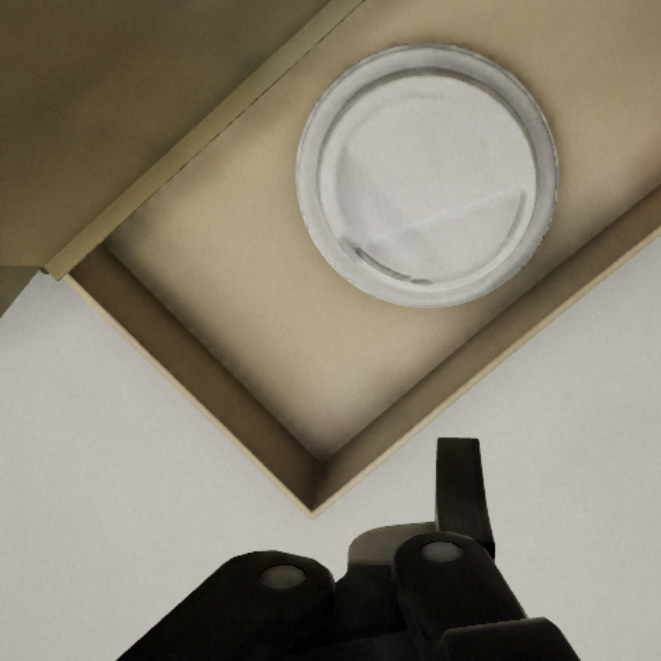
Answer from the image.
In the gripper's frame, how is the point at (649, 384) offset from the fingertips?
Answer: right by 5.9 cm, down by 5.7 cm, forward by 21.0 cm
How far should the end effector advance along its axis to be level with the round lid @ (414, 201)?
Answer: approx. 18.7 cm
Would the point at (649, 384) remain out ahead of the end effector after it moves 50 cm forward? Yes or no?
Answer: no
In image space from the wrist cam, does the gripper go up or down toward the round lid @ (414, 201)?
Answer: up
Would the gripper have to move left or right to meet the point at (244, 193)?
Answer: left
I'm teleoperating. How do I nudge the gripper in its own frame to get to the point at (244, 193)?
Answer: left by 9.0 cm, up by 1.8 cm, forward by 20.7 cm
